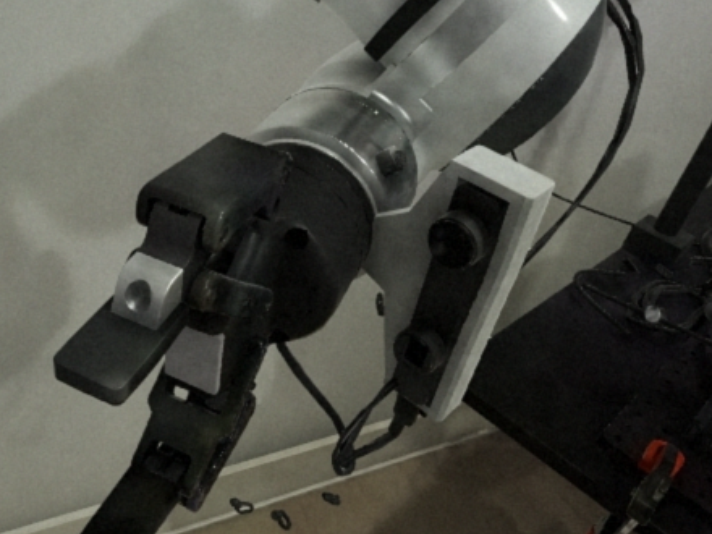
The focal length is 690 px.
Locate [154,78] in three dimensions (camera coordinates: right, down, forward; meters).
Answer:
(-0.219, -0.205, 0.732)

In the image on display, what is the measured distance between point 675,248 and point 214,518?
92.1 cm

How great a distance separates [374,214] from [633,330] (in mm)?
629

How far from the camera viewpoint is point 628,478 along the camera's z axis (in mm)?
656

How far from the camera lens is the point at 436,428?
5.119 ft

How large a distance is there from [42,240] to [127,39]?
0.256 metres

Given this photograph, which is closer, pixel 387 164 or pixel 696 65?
pixel 387 164

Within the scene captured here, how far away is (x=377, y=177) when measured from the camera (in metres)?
0.311

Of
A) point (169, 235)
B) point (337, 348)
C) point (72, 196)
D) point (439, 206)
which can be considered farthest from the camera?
point (337, 348)

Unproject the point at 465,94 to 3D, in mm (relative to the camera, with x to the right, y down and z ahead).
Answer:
(49, -80, 331)

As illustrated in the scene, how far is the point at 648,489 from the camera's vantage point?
59.2cm

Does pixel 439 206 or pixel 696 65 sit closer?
pixel 439 206

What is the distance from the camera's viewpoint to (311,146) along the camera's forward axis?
0.305 metres

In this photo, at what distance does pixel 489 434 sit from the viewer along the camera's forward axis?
1699mm

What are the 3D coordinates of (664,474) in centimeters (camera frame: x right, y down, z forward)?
(24.9, 17.0, 60.5)

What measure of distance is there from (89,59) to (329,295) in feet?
1.725

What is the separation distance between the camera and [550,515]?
155.1 cm

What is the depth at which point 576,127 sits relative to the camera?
118.6 centimetres

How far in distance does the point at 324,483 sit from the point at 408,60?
4.085 ft

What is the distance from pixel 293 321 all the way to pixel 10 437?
823mm

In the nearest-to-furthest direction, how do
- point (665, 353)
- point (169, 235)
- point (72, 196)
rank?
point (169, 235)
point (72, 196)
point (665, 353)

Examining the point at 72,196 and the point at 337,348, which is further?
the point at 337,348

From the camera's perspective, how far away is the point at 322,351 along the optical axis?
1.199 m
